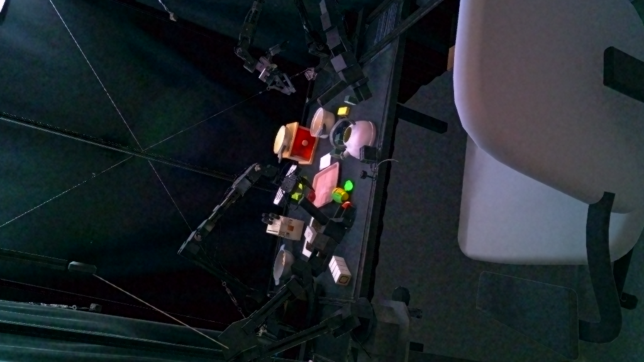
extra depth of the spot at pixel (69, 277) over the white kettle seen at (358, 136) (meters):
0.2
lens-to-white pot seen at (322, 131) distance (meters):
1.7
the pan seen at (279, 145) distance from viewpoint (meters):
2.0
